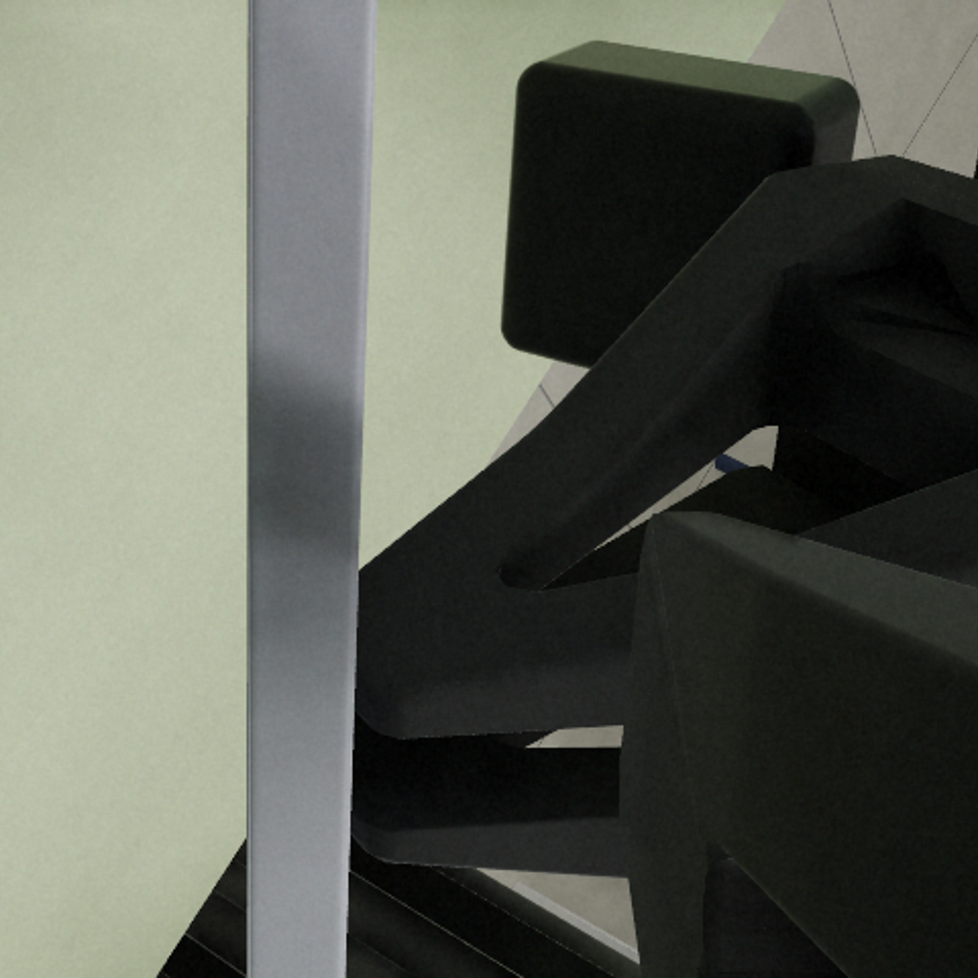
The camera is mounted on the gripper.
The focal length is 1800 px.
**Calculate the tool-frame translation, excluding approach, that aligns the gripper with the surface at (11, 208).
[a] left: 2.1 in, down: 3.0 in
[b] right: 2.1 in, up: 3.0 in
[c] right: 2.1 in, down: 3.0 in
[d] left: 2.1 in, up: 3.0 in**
[a]

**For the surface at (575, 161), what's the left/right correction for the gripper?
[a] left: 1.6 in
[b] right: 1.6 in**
[b]

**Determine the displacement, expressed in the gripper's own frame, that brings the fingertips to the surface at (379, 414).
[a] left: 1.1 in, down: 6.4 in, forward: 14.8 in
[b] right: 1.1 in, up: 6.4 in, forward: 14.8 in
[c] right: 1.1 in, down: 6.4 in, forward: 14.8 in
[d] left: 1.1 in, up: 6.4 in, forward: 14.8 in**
[c]

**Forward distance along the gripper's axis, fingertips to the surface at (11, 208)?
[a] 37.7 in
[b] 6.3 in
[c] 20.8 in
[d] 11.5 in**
[d]

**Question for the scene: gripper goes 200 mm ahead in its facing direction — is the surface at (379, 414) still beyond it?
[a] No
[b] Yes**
[b]

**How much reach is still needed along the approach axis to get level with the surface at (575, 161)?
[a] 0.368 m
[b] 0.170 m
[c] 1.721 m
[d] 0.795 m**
[b]

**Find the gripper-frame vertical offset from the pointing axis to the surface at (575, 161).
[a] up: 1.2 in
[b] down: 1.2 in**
[b]

